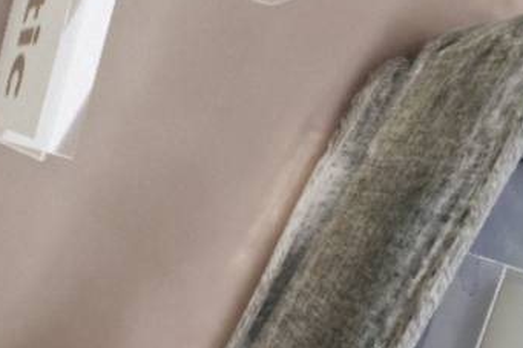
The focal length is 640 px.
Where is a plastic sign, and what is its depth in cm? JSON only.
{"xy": [54, 34], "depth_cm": 16.7}
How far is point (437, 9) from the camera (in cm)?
28.3
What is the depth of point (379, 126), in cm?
26.7
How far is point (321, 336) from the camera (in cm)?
23.2
